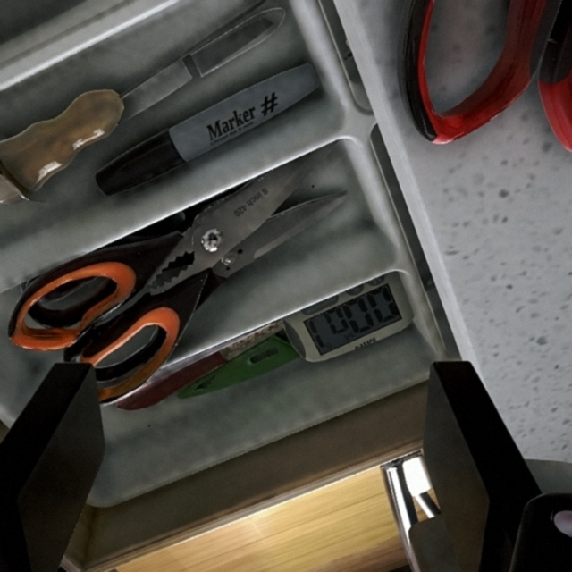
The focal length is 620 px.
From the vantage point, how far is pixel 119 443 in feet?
1.596

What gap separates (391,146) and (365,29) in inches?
2.08

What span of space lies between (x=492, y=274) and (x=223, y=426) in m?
0.268

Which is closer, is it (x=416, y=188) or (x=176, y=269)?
(x=416, y=188)

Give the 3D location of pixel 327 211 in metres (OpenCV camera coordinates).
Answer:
(0.026, -0.047, 0.393)

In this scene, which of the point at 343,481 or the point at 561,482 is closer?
the point at 561,482

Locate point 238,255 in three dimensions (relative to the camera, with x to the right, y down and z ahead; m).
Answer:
(-0.030, -0.019, 0.388)

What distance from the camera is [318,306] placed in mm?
413

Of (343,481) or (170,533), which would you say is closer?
(170,533)

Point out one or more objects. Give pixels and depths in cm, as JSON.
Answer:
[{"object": "orange handled scissors", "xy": [180, 300], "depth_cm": 36.9}, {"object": "utensil", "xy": [77, 129], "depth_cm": 32.6}, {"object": "marker", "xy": [256, 105], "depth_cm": 33.9}]

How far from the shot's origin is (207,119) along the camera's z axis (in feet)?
1.124

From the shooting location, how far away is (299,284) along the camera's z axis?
1.293 feet

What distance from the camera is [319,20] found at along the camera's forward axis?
0.969 feet

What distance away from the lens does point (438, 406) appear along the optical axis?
0.110 m

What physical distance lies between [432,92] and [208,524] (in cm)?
32.5

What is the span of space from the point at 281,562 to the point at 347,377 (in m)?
1.587

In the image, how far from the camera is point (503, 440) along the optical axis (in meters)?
0.092

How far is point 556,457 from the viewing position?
0.320 metres
